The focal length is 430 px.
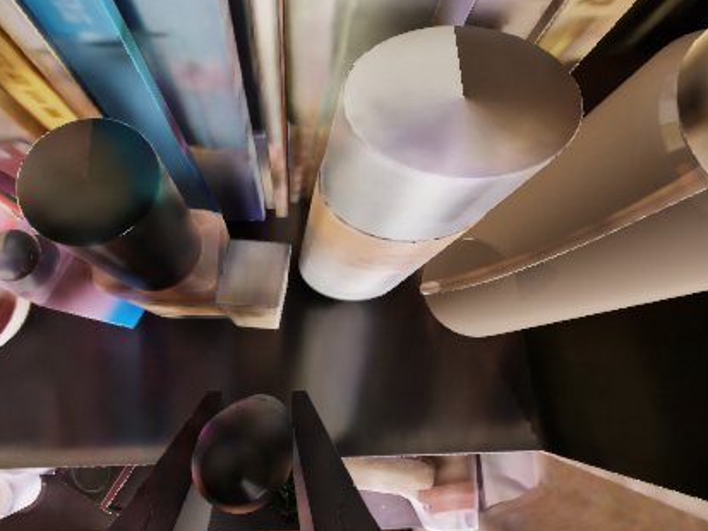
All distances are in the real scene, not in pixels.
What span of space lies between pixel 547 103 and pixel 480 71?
1.2 cm

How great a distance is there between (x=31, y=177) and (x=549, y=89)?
3.49 inches

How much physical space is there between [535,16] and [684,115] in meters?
0.035

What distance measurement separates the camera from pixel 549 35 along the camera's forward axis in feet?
0.288

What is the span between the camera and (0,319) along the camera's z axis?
0.435ft

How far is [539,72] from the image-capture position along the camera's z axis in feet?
0.258

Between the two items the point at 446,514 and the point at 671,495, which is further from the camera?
the point at 446,514

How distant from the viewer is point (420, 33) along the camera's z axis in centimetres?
7.7

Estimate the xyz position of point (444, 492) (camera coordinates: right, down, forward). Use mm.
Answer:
(140, 373, 737)

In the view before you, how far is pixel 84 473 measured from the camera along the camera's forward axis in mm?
704

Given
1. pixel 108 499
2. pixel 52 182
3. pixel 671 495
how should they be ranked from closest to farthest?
pixel 52 182 → pixel 671 495 → pixel 108 499

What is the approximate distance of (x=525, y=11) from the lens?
3.36 inches

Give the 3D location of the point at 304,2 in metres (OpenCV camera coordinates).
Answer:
(-0.011, -0.052, 0.085)

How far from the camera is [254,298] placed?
0.110m

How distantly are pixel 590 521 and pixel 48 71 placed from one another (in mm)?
713

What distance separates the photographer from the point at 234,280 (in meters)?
0.109

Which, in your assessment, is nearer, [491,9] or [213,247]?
[491,9]
